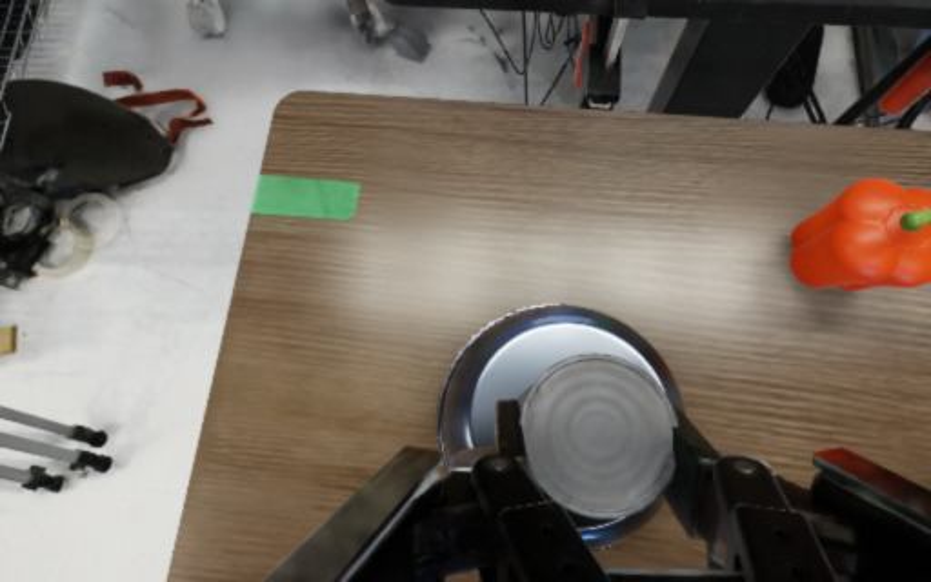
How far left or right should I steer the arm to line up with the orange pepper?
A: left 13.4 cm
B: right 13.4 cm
B
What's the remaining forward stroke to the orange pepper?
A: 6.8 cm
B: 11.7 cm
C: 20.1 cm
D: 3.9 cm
A
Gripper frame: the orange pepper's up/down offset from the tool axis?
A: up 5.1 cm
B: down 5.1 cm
A
